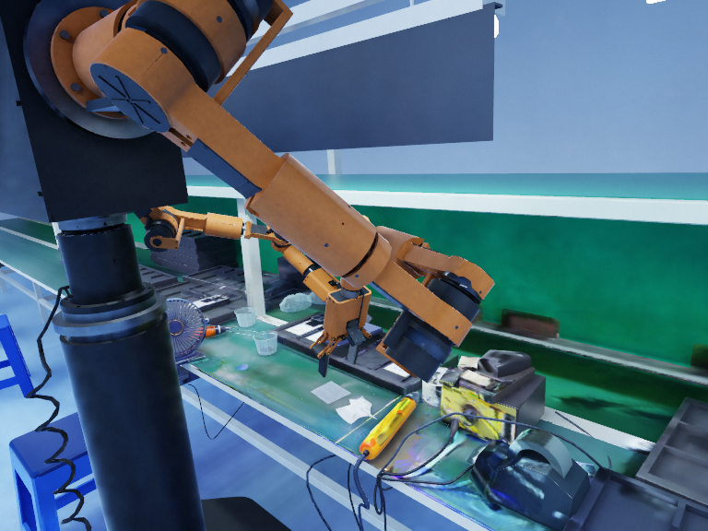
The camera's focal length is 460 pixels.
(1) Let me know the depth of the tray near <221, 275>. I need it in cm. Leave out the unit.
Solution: 189.4
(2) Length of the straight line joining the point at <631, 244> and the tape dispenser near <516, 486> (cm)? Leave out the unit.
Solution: 64.9
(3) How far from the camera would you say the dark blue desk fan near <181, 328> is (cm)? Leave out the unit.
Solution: 116.6
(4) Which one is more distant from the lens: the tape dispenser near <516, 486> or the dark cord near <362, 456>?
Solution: dark cord
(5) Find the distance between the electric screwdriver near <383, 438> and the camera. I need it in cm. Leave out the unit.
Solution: 78.5
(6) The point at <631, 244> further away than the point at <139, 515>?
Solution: yes
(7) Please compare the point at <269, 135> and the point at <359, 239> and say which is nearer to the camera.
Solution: point at <359, 239>
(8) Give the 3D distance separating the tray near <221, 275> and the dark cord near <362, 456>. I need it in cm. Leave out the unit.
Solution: 129.1
